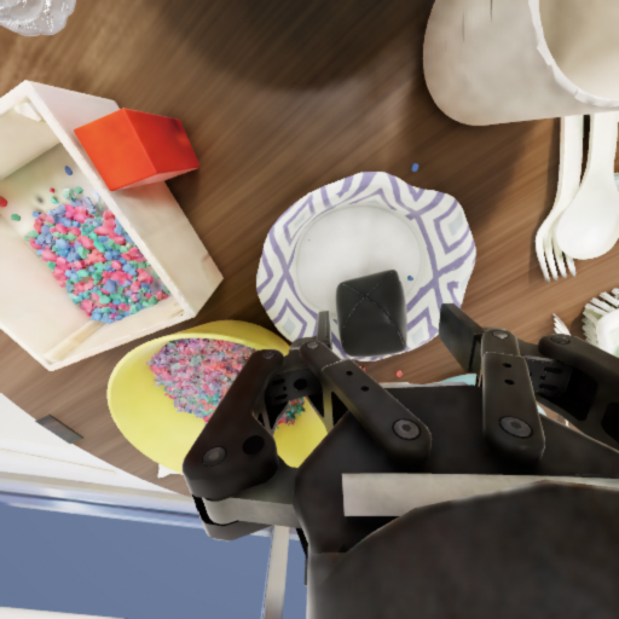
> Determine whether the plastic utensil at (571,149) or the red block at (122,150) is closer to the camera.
red block
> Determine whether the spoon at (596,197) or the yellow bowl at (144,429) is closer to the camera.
spoon
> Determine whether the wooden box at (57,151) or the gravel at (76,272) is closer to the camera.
wooden box
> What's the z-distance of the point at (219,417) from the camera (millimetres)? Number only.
85
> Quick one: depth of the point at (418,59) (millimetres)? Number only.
161
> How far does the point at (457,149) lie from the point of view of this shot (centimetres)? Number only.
18.3
